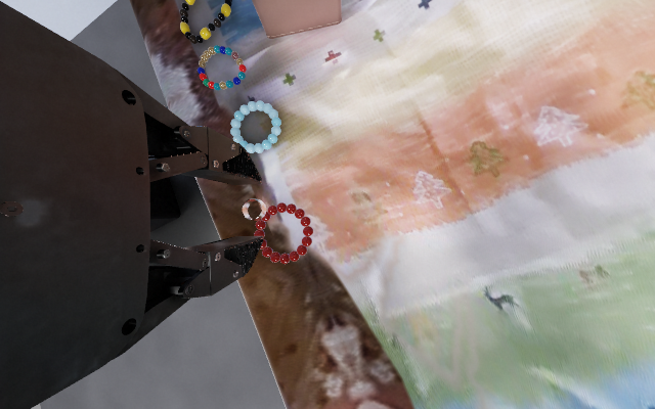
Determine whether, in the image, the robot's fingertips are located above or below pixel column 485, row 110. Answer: below
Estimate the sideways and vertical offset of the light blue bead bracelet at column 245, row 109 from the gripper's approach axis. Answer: left by 4.8cm, up by 13.0cm
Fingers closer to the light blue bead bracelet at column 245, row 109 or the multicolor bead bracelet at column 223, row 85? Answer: the light blue bead bracelet
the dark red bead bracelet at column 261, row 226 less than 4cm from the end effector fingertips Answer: no
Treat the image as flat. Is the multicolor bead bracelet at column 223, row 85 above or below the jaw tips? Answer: above
